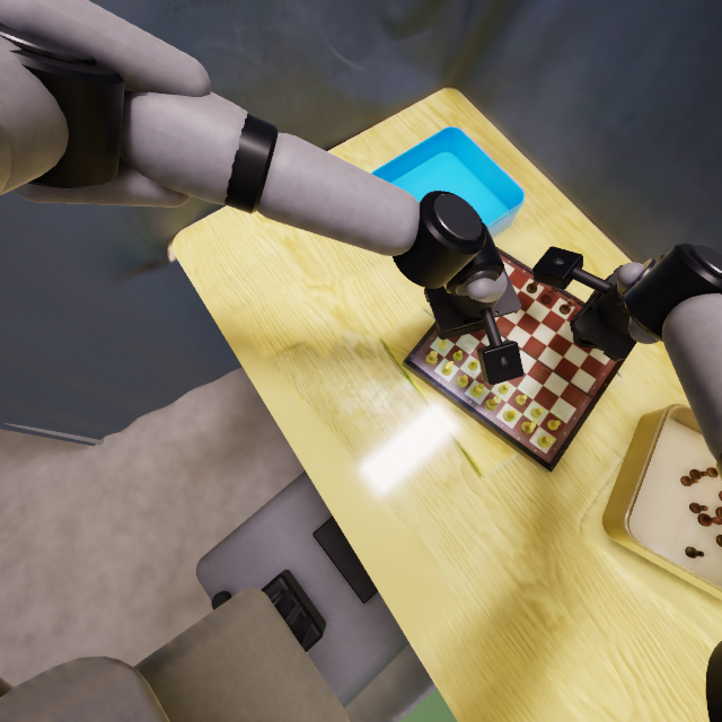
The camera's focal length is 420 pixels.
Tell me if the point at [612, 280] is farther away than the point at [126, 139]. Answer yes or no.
yes

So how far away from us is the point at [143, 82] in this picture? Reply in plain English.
Around 24.6 cm.

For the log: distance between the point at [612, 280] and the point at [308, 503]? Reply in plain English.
Around 84.3 cm, point to point.

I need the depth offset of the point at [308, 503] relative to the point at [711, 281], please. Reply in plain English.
76.7 cm behind.

